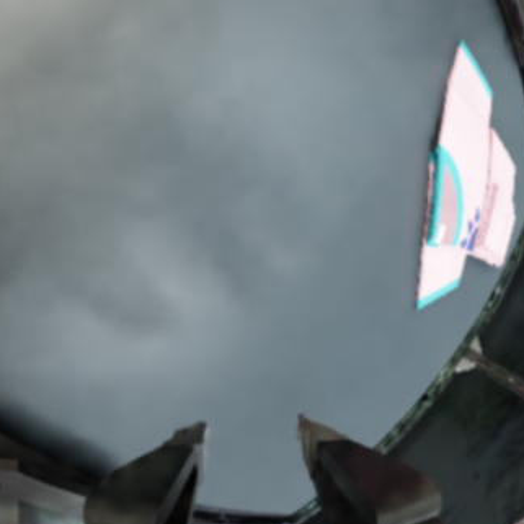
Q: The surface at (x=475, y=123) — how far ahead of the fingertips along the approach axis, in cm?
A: 14.9
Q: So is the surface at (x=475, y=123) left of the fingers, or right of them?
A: right
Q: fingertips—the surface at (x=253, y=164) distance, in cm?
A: 13.7
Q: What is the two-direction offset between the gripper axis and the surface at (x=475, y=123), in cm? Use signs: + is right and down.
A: [25.8, -20.8]
